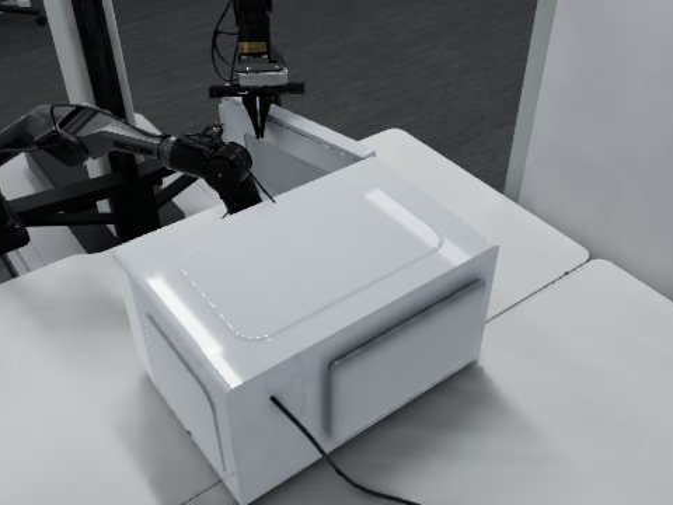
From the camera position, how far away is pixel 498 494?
101.9 centimetres

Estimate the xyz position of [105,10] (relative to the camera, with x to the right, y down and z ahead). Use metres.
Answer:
(-0.450, -0.471, 1.443)

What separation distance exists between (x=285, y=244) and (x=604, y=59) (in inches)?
25.15

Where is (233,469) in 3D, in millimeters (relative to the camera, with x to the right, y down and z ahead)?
(-132, 277, 944)

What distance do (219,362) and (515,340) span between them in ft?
1.885

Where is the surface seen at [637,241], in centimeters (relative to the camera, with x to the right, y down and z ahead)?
(54.3, -1.9, 132.2)

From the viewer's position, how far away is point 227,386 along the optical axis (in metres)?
0.843

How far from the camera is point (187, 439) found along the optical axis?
3.575 ft

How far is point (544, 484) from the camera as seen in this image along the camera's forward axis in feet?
3.380

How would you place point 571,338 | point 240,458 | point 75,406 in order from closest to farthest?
point 240,458
point 75,406
point 571,338

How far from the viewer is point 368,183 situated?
1142 millimetres

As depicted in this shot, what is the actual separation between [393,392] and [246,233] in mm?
305

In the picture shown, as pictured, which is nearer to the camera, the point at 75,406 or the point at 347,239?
the point at 347,239

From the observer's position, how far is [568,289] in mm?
1334

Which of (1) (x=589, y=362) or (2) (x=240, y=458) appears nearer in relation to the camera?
(2) (x=240, y=458)

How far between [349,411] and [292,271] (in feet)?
0.669

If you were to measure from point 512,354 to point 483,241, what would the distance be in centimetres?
26.8

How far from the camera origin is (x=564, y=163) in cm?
139.0

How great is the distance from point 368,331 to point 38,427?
0.535 metres

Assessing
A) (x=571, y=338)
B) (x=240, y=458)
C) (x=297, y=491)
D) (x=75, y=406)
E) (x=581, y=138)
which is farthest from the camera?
(x=581, y=138)

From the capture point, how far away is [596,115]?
128.7cm

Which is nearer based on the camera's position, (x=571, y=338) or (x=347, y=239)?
(x=347, y=239)

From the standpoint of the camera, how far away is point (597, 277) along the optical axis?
1.359 metres
